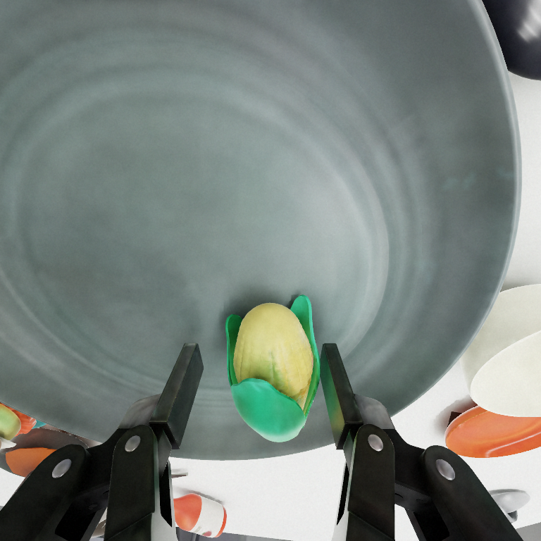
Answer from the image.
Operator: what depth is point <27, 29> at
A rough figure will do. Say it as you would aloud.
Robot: six centimetres
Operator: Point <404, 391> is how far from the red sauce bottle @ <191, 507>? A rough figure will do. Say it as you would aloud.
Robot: thirty-three centimetres
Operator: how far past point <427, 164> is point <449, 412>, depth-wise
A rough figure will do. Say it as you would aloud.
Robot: eleven centimetres
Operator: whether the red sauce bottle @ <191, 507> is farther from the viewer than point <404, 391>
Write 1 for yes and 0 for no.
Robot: 1
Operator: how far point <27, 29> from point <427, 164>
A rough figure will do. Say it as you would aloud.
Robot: thirteen centimetres
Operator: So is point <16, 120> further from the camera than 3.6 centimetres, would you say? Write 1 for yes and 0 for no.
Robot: 1
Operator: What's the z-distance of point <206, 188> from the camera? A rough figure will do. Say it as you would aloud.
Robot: nine centimetres
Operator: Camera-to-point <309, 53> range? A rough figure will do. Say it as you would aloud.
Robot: six centimetres
